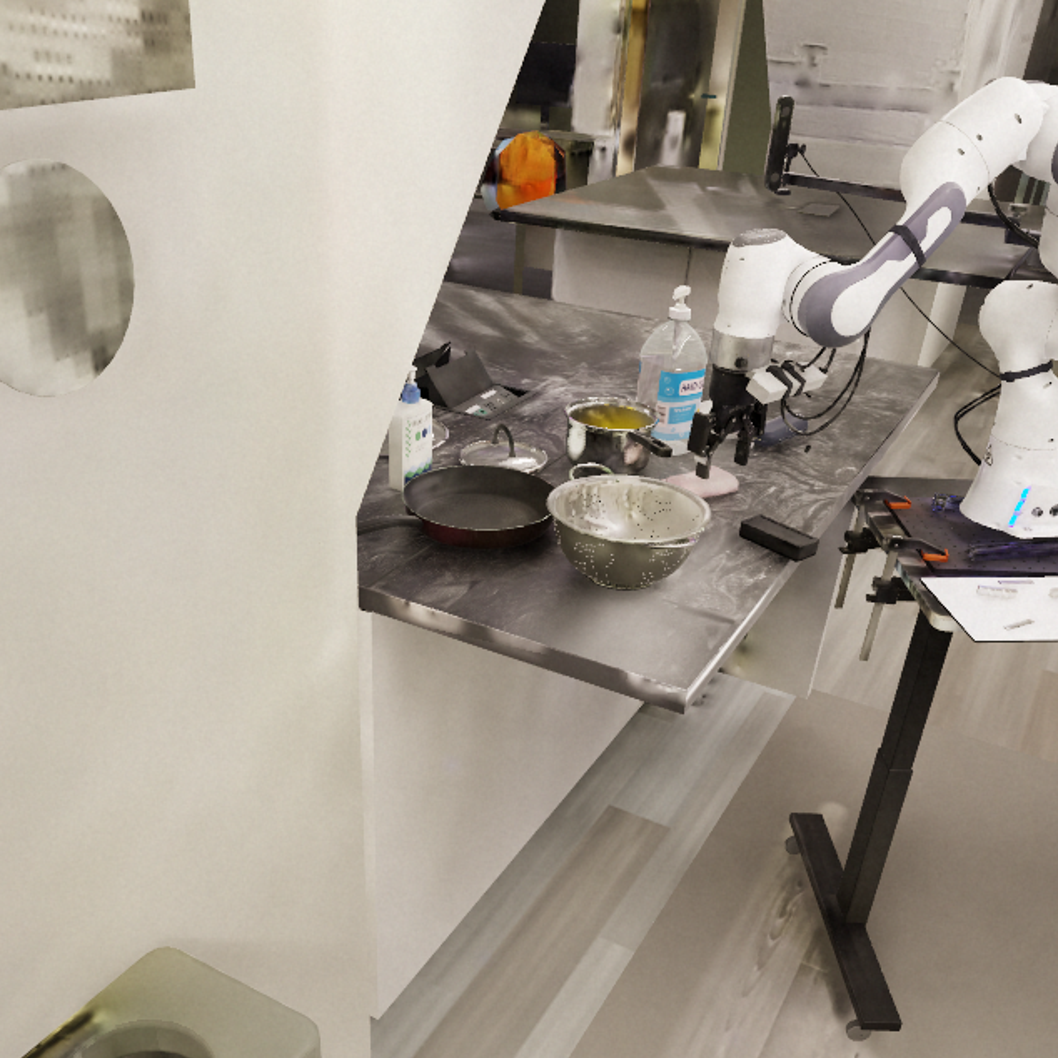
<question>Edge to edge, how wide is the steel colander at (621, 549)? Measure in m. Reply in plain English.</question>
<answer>The steel colander at (621, 549): about 0.21 m.</answer>
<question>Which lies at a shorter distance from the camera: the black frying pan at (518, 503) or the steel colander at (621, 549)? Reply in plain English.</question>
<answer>The steel colander is nearer the lens.</answer>
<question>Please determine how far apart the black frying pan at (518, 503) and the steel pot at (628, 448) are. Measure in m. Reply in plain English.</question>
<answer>That's roughly 0.24 m.</answer>
